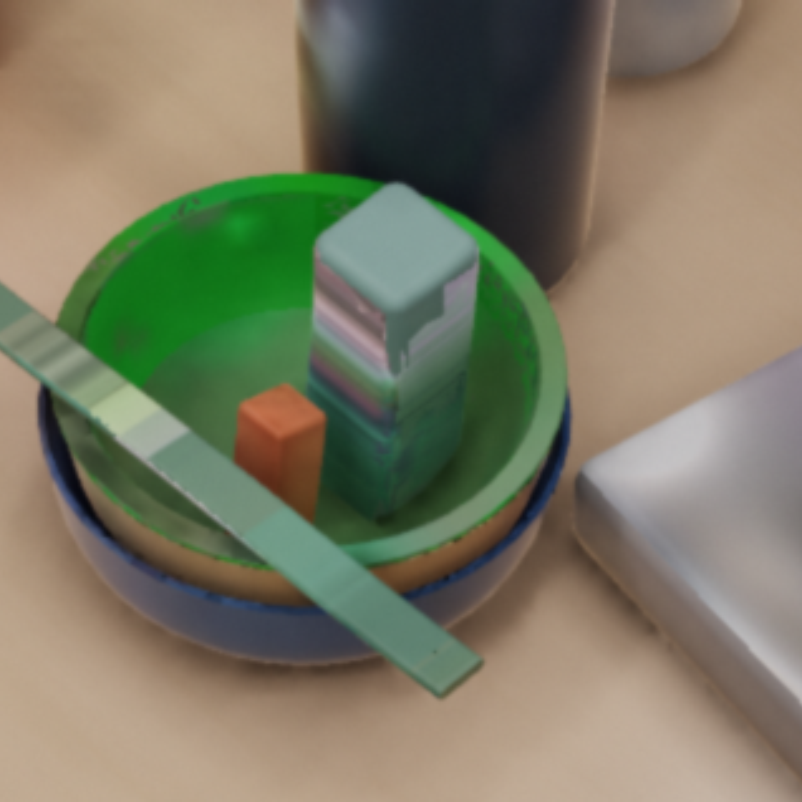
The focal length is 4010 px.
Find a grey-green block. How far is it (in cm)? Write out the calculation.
Position in the image: (384, 414)
Edge pixels: (310, 347), (468, 356)
Span in pixels = sqrt((468 - 310)**2 + (356 - 347)**2) = 158 px
Physical span ~ 4.4 cm
Depth = focal length * physical span / span in pixels = 4010 * 4.4 / 158 = 111.7 cm
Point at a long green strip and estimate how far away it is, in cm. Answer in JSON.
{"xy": [273, 538], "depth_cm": 106.7}
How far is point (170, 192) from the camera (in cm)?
124.0
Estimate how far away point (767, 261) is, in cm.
123.0
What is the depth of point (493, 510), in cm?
108.6
